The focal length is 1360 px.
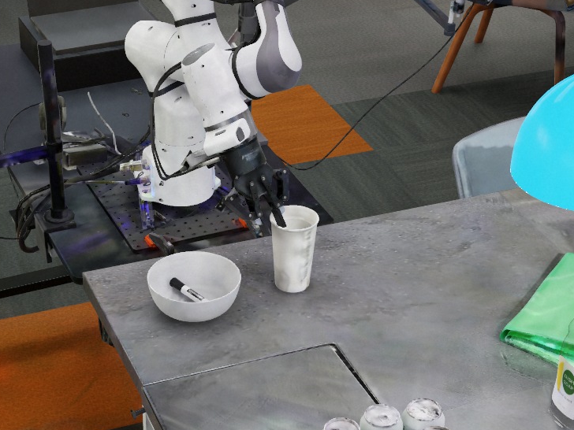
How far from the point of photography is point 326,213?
3.049m

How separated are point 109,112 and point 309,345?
123.5cm

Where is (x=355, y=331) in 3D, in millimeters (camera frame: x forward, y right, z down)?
(2463, 125, 212)

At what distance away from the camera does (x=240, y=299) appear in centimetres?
254.2

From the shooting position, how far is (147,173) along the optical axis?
3.041 meters

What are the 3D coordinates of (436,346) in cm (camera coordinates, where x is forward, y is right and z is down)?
(243.2, 26.7, 23.5)

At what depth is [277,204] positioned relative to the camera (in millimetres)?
2488

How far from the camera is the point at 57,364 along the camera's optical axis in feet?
12.972

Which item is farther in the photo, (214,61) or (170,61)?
(170,61)

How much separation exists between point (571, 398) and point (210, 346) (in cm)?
63.2

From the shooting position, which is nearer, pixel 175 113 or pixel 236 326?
pixel 236 326

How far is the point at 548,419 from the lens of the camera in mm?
2262

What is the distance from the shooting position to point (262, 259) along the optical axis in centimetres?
266.4

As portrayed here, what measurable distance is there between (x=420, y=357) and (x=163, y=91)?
2.818 feet

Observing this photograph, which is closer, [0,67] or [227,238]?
[227,238]

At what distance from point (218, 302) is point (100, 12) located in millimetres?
1525

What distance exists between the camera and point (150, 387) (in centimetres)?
230.9
